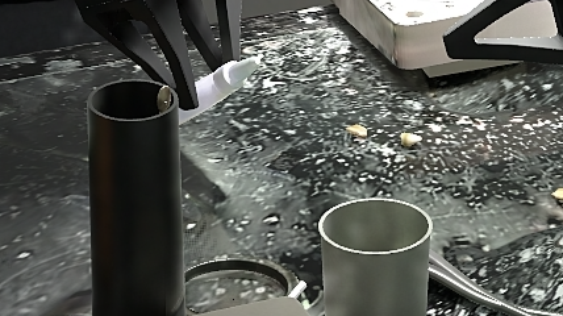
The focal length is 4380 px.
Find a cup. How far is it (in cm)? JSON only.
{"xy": [358, 250], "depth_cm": 227.9}
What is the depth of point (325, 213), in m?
2.313
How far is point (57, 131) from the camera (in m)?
2.510
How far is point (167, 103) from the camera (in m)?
2.219
